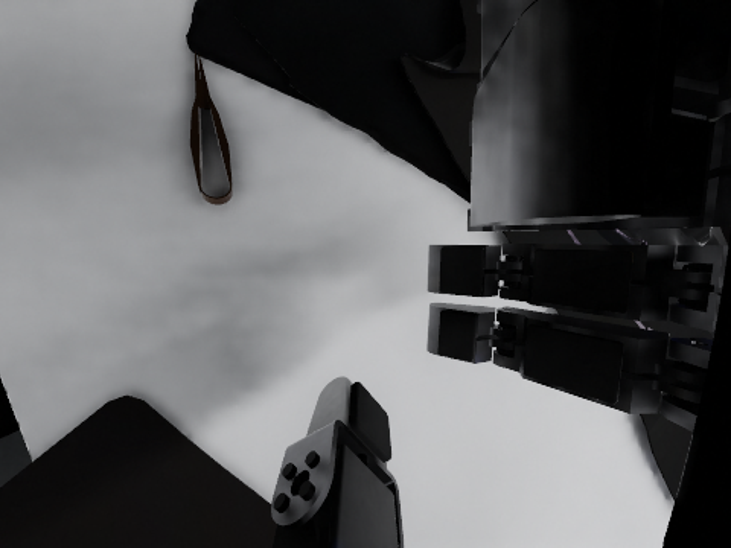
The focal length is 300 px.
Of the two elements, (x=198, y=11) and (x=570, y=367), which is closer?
(x=570, y=367)

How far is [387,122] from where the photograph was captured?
0.227 meters

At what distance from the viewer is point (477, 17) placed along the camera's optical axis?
238mm

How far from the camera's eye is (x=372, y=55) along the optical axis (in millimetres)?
224

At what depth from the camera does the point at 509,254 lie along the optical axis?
0.133m

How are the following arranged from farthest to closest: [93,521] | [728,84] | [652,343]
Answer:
[93,521], [652,343], [728,84]

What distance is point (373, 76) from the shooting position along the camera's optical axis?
22.4 centimetres

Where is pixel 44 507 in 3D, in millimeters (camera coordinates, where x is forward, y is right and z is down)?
(123, -135, 98)

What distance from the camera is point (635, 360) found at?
98 millimetres

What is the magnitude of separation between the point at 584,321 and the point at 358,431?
0.094 m

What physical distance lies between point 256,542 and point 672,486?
305mm

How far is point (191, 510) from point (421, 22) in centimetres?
35.4

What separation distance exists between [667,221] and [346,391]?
0.331 feet

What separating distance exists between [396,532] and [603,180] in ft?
0.329

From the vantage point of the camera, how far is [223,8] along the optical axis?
0.210 meters

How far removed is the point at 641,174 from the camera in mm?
32

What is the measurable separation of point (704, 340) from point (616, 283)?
3.1 cm

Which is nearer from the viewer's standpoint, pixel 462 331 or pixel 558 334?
pixel 558 334

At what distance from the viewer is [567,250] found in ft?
0.366

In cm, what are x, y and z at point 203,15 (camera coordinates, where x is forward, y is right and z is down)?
(20.3, -11.1, -17.5)

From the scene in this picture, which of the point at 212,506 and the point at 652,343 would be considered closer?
the point at 652,343

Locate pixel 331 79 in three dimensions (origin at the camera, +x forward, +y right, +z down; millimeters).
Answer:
(216, -25, -138)

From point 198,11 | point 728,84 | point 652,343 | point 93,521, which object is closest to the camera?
point 728,84
